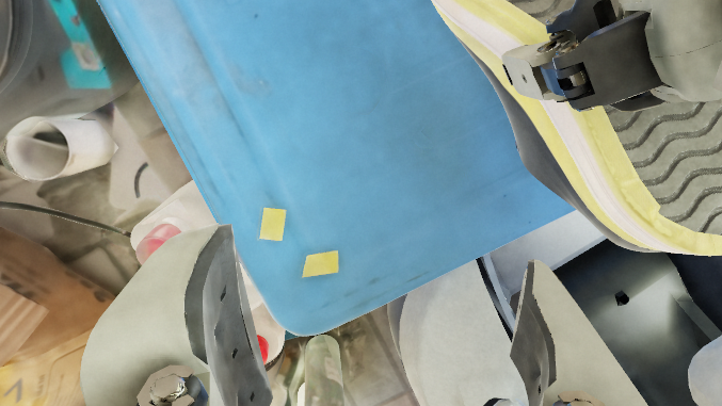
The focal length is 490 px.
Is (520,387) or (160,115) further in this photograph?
(520,387)

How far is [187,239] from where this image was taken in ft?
0.309

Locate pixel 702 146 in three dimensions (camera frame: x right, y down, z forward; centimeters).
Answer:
(14.5, -2.4, 20.3)

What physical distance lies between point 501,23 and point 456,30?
4.3 centimetres

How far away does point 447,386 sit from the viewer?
60.5cm

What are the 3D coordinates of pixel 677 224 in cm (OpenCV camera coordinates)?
(13.3, 0.9, 20.0)

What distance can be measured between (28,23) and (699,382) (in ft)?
1.996

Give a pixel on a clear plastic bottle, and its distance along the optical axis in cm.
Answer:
[317,350], 89.7 cm

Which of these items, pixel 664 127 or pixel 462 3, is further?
pixel 462 3

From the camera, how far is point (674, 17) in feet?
0.436

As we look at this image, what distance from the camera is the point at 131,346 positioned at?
79 millimetres

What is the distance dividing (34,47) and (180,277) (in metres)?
0.504

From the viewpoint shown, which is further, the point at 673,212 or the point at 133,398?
the point at 673,212

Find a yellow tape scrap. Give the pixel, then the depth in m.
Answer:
[326,261], 0.372 m

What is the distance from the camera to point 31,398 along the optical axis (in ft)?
2.197

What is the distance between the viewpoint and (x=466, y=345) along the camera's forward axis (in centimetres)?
59.1

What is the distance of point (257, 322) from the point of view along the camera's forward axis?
0.710m

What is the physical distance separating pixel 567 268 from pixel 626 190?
1.900ft

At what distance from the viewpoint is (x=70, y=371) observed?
29.34 inches

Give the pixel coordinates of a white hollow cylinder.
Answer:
(69, 157)
